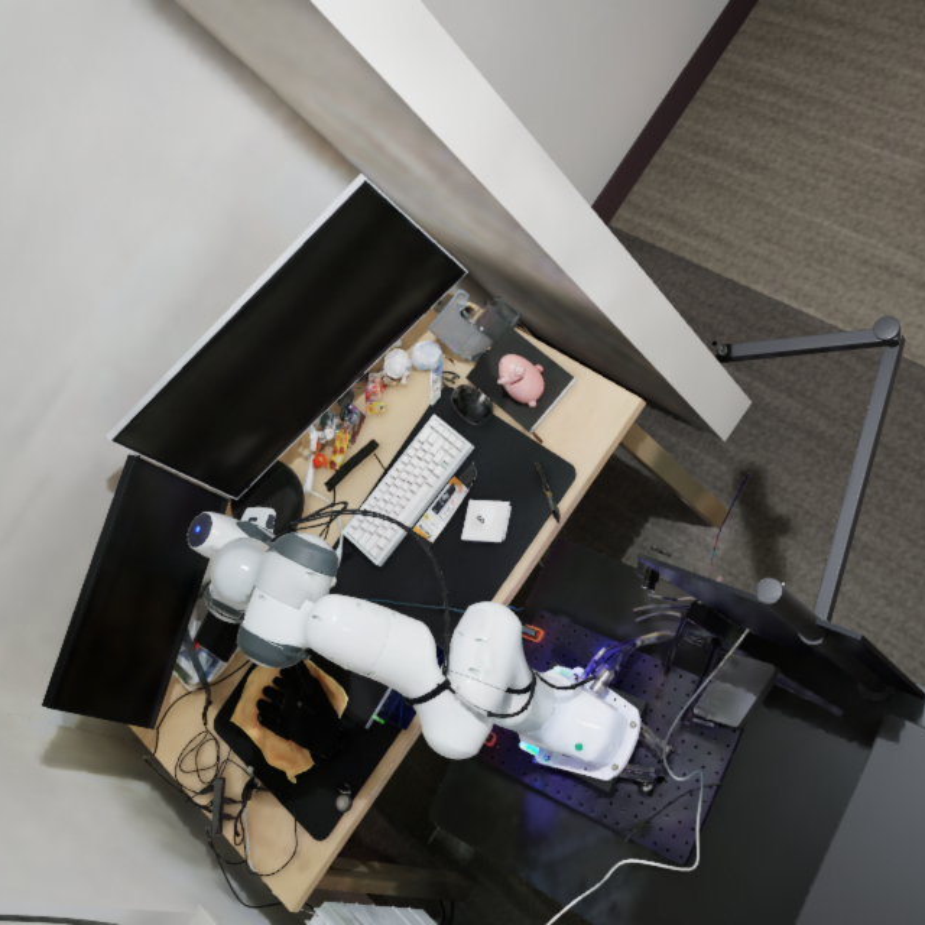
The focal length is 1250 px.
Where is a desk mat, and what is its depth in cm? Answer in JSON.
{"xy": [487, 568], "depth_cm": 247.5}
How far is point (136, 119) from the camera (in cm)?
239.4
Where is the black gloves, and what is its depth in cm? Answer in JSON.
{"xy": [301, 716], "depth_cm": 254.2}
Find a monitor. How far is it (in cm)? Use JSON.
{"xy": [273, 402], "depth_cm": 258.4}
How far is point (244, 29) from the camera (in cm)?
217.4
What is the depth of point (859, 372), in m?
3.008
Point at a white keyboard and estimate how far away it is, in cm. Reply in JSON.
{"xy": [412, 467], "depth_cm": 260.6}
